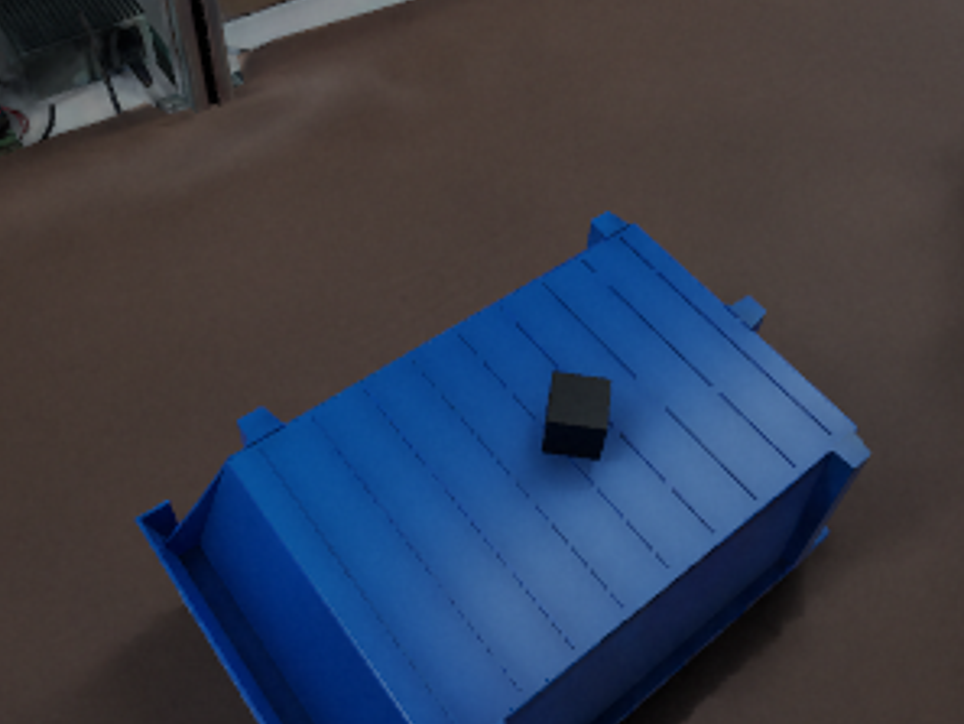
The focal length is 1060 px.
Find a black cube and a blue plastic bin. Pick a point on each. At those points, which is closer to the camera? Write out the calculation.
Black cube: pixel (566, 430), depth ≈ 60.5 cm
Blue plastic bin: pixel (485, 650), depth ≈ 55.0 cm
Compare the depths: 55.0 < 60.5
Answer: blue plastic bin
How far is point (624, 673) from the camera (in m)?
0.64
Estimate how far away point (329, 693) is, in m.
0.57
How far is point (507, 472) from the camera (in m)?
0.62
